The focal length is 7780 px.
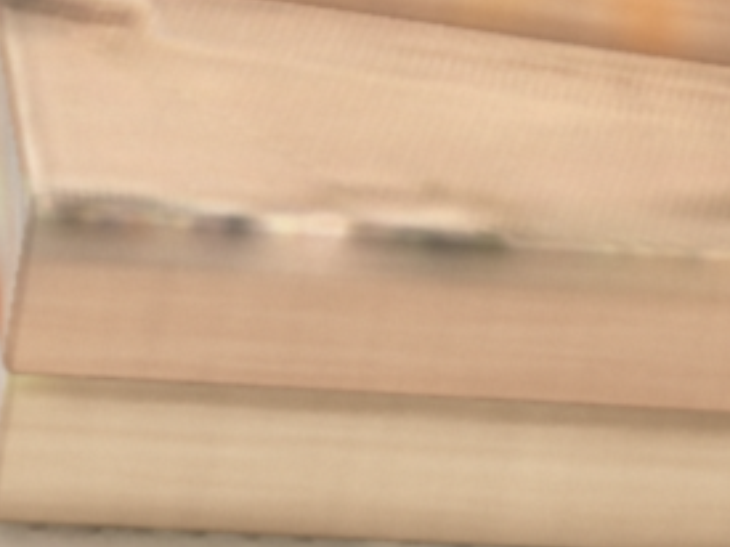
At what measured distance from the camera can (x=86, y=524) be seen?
35.76 inches

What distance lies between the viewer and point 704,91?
3.024ft

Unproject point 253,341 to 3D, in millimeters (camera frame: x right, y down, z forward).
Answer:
(-13, 8, 893)

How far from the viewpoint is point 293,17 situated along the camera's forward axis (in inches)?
36.26

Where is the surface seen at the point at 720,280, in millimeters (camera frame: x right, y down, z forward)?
(41, 1, 896)

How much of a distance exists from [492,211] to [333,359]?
0.083 ft

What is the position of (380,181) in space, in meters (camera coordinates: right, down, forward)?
(0.002, -0.011, 0.895)

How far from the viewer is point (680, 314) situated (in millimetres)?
898

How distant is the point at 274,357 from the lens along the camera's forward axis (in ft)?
2.935

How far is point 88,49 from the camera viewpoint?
0.908 metres

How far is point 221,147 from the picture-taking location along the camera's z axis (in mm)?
895

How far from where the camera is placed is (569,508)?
36.06 inches

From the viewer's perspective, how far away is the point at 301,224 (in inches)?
34.84
